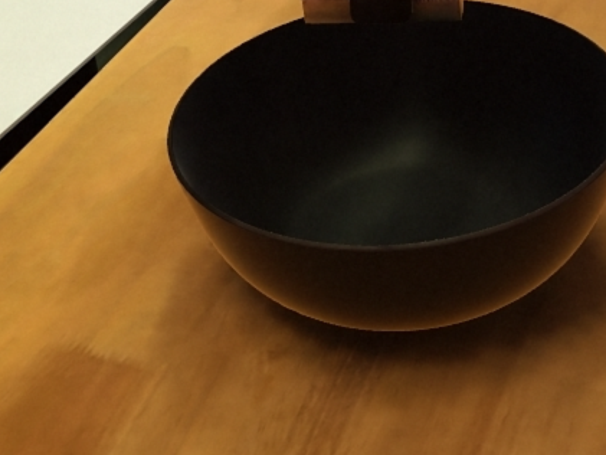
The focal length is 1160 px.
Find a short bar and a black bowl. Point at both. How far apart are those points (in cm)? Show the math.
Short bar: at (444, 3), depth ≈ 40.8 cm
Black bowl: at (376, 202), depth ≈ 49.1 cm
Offset across the image ≈ 7.2 cm
Depth offset = 49.1 − 40.8 = 8.3 cm
Straight-line distance = √(offset across the image² + depth offset²) = √(7.2² + 8.3²) = 11.0 cm
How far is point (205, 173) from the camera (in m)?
0.467
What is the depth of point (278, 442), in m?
0.396
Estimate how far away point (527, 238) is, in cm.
37.4
